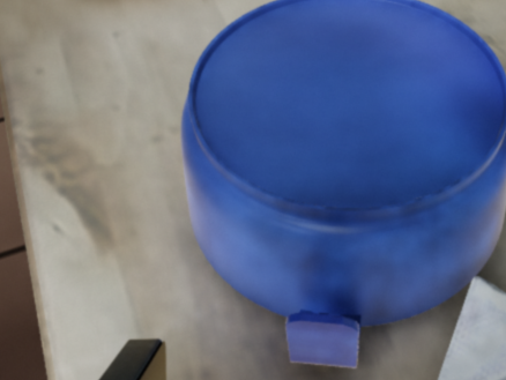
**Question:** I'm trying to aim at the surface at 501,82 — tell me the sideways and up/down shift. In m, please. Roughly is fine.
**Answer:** right 0.04; up 0.06

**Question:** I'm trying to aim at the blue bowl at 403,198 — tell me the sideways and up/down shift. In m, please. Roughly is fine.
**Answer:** right 0.01; up 0.03

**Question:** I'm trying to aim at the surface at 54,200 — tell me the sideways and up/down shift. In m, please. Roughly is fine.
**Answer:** left 0.10; up 0.02

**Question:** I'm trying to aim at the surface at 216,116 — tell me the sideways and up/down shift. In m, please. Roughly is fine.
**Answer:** left 0.04; up 0.05

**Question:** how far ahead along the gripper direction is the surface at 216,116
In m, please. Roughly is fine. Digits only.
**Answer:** 0.05

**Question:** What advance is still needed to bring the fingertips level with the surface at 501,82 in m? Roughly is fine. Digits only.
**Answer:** 0.06

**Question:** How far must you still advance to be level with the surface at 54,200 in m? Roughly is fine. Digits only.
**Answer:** 0.08

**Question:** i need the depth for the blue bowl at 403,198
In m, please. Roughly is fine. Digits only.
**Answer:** 0.19

